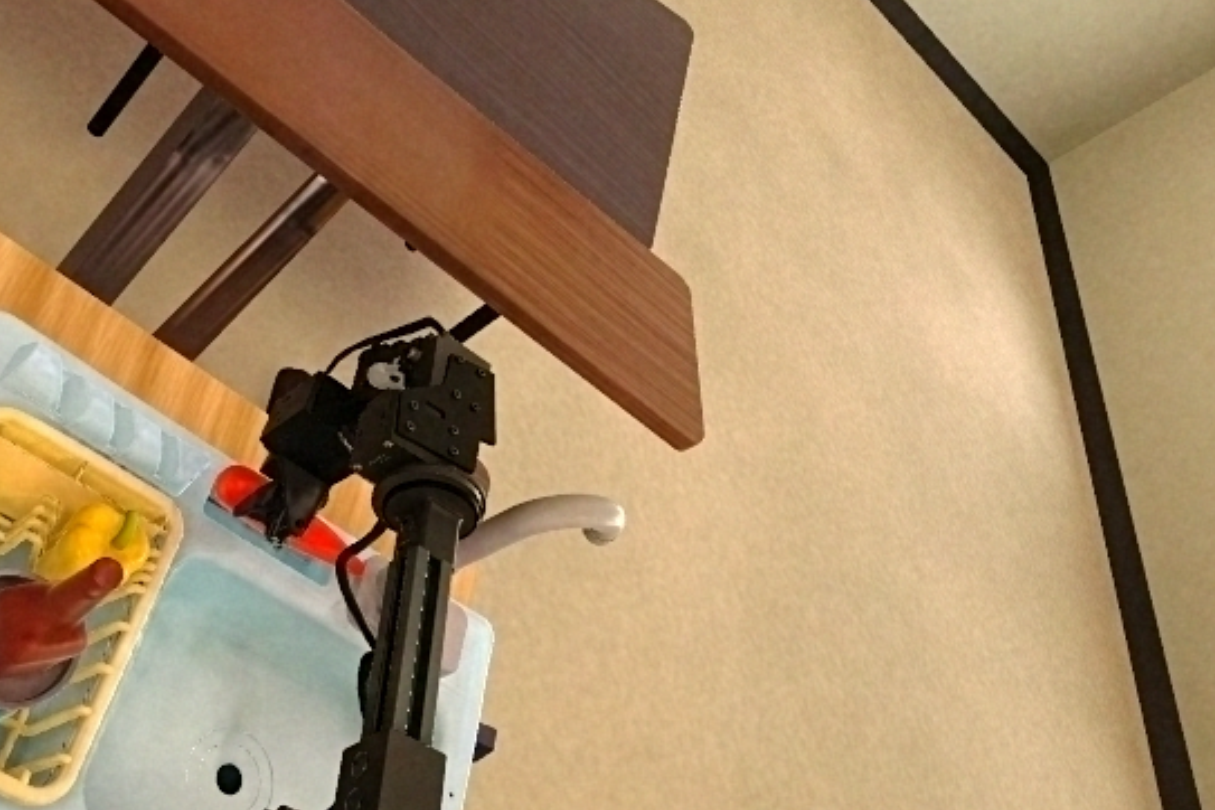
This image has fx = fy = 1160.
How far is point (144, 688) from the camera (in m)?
0.675
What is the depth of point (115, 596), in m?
0.634
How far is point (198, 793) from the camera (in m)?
0.671
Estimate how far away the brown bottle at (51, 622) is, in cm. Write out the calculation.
True size ≈ 3.6 cm
Edges: (39, 582), (63, 659)
Size in the image = √((63 - 39)² + (659 - 582)²) = 81 px
Depth = focal length × true size / size in the image = 1160 × 3.6 / 81 = 51.6 cm
